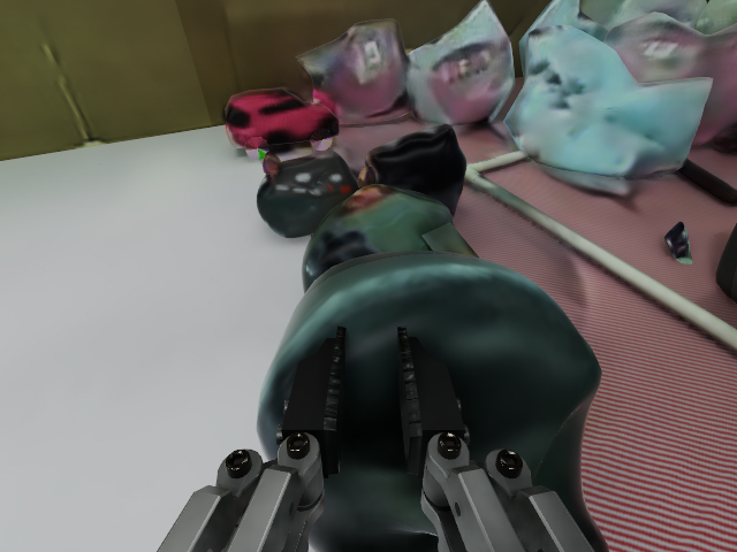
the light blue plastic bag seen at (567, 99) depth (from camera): 27.3 inches.
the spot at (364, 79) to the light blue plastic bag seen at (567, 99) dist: 18.1 inches.
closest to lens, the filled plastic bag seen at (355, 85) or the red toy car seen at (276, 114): The red toy car.
